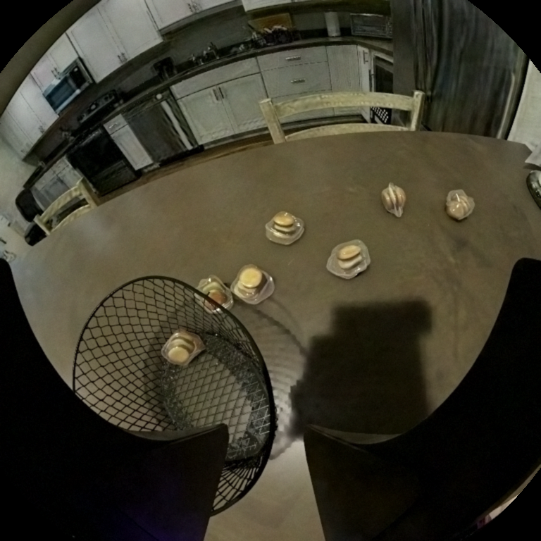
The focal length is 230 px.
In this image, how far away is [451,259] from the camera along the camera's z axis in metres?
0.22

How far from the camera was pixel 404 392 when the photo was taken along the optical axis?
174 mm

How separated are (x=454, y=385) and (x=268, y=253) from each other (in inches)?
10.46

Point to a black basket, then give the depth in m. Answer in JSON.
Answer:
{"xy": [263, 438], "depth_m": 0.181}

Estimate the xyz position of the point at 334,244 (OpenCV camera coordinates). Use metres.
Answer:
(0.077, -0.031, 0.272)

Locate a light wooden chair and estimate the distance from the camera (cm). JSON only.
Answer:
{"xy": [413, 116], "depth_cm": 44.8}

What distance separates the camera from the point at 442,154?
31.1cm

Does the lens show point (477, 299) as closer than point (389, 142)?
Yes

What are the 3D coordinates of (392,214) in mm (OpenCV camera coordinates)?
(164, -75, 273)

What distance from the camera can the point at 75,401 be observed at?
0.061ft

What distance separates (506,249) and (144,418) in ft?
1.75

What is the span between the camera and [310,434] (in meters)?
0.08

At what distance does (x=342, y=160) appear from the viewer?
0.35 m

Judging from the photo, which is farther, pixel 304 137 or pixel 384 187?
pixel 304 137

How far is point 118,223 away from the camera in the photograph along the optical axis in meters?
0.42

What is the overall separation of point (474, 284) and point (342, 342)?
0.593ft

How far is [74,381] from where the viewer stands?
14.2cm

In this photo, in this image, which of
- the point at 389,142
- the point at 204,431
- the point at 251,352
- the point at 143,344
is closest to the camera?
the point at 204,431

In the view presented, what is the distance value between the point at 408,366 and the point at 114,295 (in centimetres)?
42.0
